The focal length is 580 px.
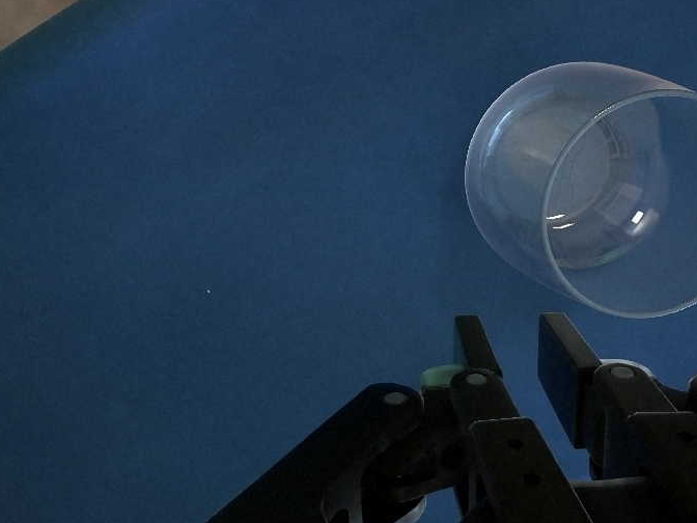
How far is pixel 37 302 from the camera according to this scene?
0.31 m

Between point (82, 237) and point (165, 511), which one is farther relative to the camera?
point (165, 511)

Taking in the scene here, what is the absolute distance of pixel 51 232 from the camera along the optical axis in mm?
298

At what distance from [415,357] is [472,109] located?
0.13m

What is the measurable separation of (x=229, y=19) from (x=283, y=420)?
20.1 centimetres

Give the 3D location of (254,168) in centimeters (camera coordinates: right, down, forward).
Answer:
(-4.4, -4.4, 28.1)

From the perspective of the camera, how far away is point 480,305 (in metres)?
0.29

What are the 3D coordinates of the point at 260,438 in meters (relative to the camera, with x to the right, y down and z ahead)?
(-0.046, 0.095, 0.323)

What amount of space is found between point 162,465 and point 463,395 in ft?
0.86

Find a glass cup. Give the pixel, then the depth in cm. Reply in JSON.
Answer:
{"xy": [619, 172], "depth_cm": 26.1}

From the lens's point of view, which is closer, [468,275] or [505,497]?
[505,497]

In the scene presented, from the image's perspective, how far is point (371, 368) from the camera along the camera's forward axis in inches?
12.08

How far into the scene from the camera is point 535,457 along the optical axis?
0.09m

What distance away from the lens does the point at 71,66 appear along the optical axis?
0.28 meters

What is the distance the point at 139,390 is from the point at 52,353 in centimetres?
4.7

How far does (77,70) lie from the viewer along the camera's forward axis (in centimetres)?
27.6

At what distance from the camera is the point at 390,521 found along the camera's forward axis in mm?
118

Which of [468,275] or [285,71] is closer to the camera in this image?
[285,71]
